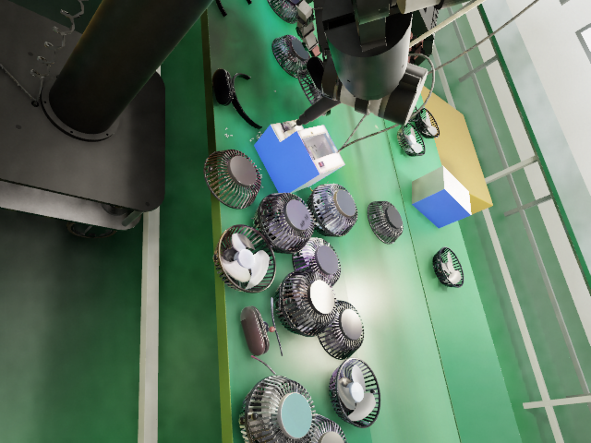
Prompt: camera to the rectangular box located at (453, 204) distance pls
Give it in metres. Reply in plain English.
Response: Maybe 1.57 meters.

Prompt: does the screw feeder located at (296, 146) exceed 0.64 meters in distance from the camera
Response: yep

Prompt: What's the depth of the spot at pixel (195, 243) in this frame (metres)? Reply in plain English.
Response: It's 1.82 meters away.

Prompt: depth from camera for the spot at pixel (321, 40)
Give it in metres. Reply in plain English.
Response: The depth is 1.06 meters.

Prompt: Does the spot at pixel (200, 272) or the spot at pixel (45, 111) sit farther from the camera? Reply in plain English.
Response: The spot at pixel (200, 272), it's more distant.

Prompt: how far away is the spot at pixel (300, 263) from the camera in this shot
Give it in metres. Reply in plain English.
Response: Maybe 1.06 meters.

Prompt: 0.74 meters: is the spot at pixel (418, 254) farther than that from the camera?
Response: yep

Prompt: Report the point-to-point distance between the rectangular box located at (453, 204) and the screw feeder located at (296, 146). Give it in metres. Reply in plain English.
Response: They're about 0.76 meters apart.

